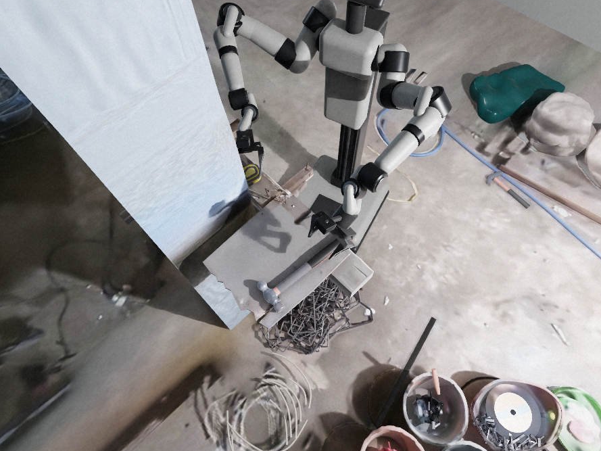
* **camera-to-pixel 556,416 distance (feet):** 5.5
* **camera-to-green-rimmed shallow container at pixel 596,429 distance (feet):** 5.6
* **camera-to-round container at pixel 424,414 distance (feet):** 5.6
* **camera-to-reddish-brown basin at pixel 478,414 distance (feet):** 5.7
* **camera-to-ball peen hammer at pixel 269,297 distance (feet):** 3.5
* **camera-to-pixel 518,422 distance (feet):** 5.5
